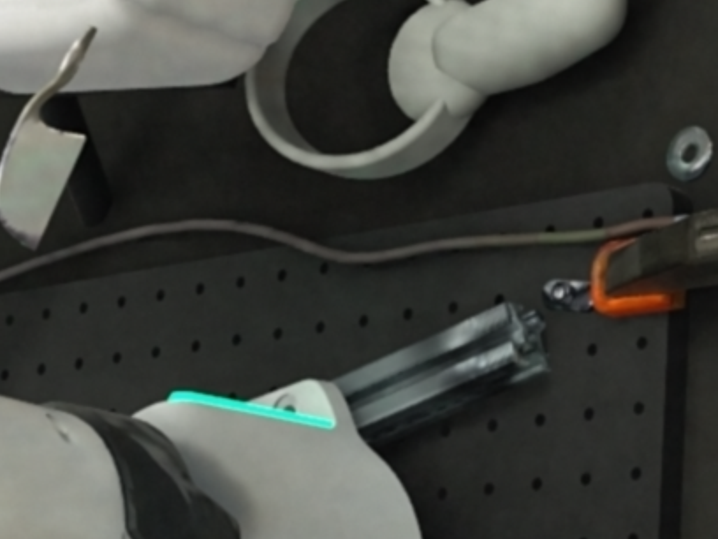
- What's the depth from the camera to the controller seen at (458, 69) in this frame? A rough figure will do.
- The controller seen at (458, 69) appears at a camera distance of 1.6 m.
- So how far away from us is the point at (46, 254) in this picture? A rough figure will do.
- The distance from the camera to the point at (46, 254) is 1.8 m.
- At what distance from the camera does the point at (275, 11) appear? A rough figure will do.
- From the lens, the point at (275, 11) is about 1.5 m away.
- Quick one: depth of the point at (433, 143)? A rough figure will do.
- The point at (433, 143) lies at roughly 1.6 m from the camera.
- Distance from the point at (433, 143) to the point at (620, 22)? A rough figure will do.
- From the point at (620, 22) to the point at (433, 143) it is 0.1 m.
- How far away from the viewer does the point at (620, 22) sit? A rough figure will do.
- In camera coordinates, the point at (620, 22) has a depth of 1.5 m.
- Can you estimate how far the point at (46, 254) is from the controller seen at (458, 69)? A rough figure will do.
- The vector from the controller seen at (458, 69) to the point at (46, 254) has a length of 0.3 m.
